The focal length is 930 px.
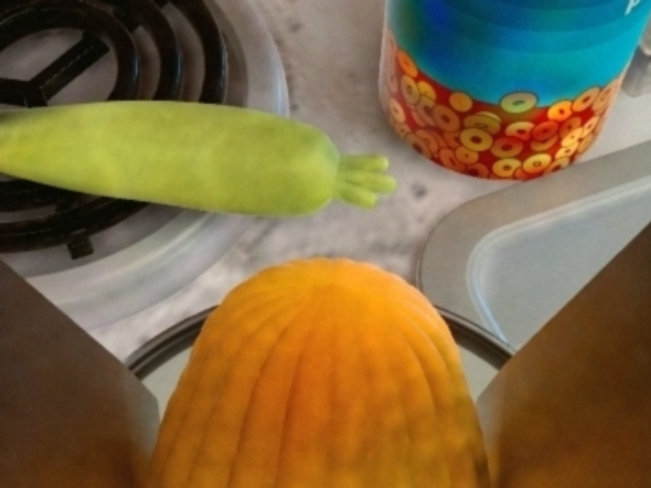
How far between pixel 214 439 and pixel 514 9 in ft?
0.461

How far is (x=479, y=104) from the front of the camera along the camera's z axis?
0.219m

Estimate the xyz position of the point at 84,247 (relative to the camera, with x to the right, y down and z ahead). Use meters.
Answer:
(-0.057, 0.001, 0.219)

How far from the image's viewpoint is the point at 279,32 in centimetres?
27.0

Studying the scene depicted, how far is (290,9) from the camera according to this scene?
275 mm

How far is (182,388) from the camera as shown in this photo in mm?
85

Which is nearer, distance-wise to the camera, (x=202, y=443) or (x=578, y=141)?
(x=202, y=443)

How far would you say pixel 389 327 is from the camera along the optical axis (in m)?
0.078

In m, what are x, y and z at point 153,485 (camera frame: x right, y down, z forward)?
(-0.016, 0.023, 0.088)

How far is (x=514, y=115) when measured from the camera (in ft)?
0.722

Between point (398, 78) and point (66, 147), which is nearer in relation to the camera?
point (66, 147)

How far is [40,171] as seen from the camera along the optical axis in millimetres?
208

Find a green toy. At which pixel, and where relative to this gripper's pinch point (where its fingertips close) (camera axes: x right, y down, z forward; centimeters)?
[276, 177], offset (-0.9, -3.6, 9.8)

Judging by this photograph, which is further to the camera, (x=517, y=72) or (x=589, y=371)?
(x=517, y=72)

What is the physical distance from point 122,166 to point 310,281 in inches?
5.19

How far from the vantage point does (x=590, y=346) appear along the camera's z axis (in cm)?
6.1

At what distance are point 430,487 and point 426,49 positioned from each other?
15.3cm
